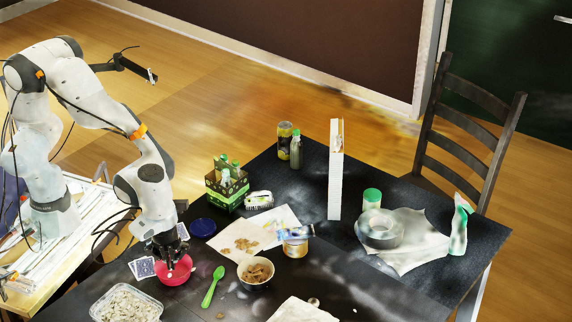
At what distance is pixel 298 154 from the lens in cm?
231.0

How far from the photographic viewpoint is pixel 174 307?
6.038 feet

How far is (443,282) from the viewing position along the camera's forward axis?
6.232ft

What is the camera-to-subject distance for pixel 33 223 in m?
1.984

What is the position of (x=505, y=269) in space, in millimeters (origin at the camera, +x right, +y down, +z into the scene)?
(1035, 510, 2921)

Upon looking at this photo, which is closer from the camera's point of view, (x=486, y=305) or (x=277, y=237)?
(x=277, y=237)

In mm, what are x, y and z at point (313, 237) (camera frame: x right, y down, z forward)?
(92, 255, 2062)

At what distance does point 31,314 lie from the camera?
1864mm

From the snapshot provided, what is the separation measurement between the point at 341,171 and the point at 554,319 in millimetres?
1369

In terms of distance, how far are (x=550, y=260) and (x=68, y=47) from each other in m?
2.394

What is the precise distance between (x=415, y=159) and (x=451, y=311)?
99.8cm

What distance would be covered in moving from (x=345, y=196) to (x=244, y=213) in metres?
0.371

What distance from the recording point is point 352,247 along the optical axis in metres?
2.023

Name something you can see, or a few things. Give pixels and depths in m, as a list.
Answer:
- tape roll [396,227]: 2.022 m
- chair [515,110]: 2.204 m
- crumpled sheet [417,232]: 2.072 m
- box [334,203]: 2.080 m

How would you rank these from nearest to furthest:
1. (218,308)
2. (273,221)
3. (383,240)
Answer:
(218,308), (383,240), (273,221)

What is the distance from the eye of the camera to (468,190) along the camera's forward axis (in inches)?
99.17

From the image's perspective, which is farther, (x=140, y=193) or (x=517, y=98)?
(x=517, y=98)

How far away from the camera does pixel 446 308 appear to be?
181.9 centimetres
